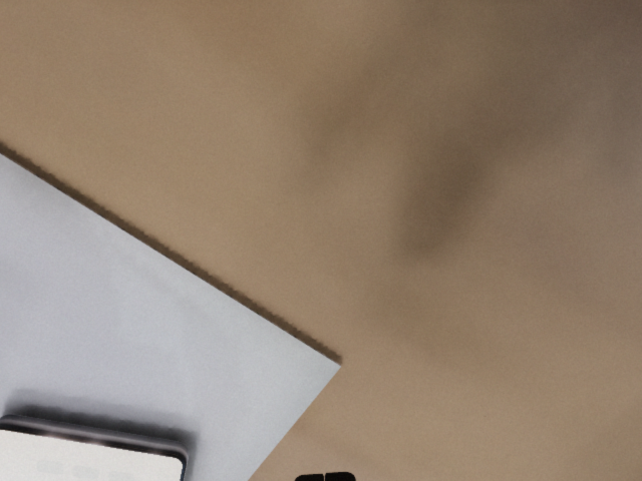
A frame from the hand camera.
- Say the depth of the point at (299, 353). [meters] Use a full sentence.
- The point at (299, 353) sits 0.211 m from the camera.
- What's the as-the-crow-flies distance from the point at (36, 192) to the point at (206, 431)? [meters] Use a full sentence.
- The point at (36, 192) and the point at (206, 431) are 0.095 m apart.
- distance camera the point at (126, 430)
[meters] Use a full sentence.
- The camera is separated from the point at (126, 430) by 0.219 m.
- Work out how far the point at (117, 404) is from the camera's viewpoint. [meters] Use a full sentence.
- Looking through the camera, the point at (117, 404) is about 0.215 m away.
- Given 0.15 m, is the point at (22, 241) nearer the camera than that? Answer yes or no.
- No
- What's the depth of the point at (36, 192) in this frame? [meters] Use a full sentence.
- The distance from the camera to the point at (36, 192) comes out to 0.190 m.
